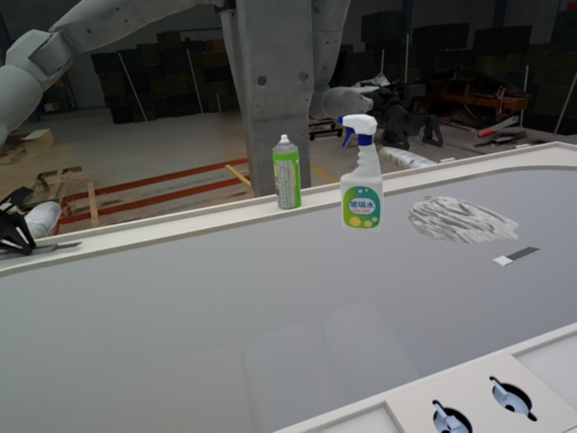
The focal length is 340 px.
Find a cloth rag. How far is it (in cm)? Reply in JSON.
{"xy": [453, 216], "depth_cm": 72.5}
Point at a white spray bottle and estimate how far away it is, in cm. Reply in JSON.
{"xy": [369, 204], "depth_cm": 73.4}
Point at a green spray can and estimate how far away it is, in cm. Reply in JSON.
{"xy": [282, 158], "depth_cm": 83.6}
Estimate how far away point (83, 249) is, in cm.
78.7
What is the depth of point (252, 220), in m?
0.843
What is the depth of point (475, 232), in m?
0.699
